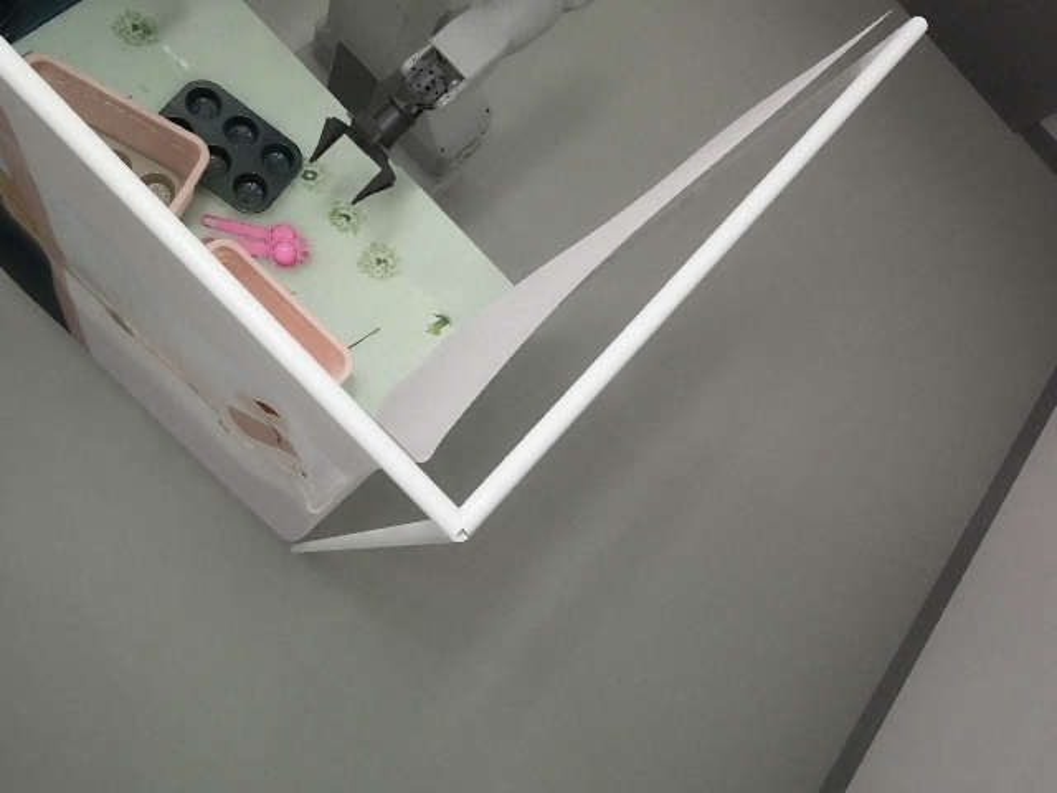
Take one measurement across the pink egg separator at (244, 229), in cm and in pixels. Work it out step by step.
Actual span ≈ 17.9 cm
Edges: (203, 225), (301, 236)
Span in pixels = √((301 - 203)² + (236 - 225)²) = 99 px
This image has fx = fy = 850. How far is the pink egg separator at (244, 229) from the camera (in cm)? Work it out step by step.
Depth = focal length × actual span / span in pixels = 850 × 17.9 / 99 = 153.7 cm
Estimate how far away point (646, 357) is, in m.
2.709
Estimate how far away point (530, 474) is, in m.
2.506
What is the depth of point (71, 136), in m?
0.626
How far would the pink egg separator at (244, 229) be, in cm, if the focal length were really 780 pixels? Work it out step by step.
Depth = focal length × actual span / span in pixels = 780 × 17.9 / 99 = 141.0 cm
